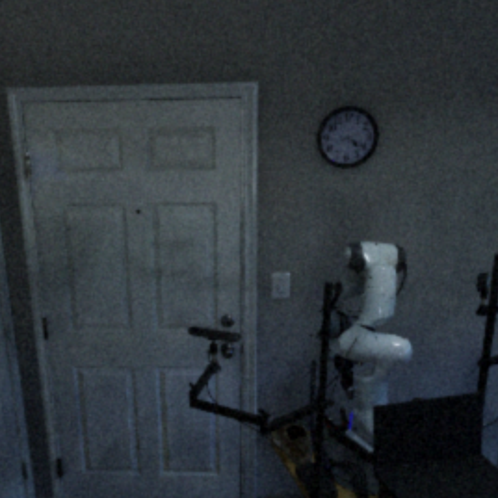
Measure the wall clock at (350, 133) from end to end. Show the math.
Actual size ~ 24.5 cm
Endpoints: (325, 159), (369, 115)
Size in pixels = sqrt((369 - 325)**2 + (159 - 115)**2) = 62 px
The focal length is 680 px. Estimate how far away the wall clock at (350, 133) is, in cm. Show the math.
Depth = focal length * actual size / size in pixels = 680 * 24.5 / 62 = 268.7 cm
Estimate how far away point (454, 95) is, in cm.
275.0
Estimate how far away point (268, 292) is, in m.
3.095
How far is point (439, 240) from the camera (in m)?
2.961
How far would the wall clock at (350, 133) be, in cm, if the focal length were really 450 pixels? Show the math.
Depth = focal length * actual size / size in pixels = 450 * 24.5 / 62 = 177.8 cm
